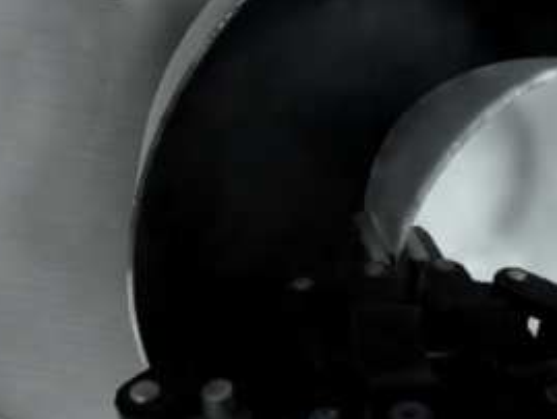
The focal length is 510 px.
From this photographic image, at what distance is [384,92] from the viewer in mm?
230

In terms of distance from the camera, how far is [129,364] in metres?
0.27

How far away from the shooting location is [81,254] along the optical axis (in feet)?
0.78

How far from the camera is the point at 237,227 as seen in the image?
0.24 meters

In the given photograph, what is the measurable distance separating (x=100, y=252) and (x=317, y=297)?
157mm

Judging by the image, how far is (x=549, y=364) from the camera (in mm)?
78

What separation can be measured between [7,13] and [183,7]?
7.6 cm

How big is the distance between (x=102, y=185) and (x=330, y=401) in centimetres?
17.1

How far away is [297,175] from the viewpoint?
0.24 metres

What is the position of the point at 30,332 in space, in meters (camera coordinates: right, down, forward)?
(-0.135, 0.068, 0.251)

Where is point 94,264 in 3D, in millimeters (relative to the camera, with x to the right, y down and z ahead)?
(-91, 28, 241)

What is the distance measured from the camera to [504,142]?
0.21 metres

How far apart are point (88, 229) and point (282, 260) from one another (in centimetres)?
9.8

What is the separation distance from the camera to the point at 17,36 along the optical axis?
0.19m

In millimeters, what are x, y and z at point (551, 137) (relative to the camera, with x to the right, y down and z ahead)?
(120, -31, 201)

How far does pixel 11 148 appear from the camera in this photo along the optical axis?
0.21 m

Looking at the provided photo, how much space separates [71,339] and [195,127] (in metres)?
0.14
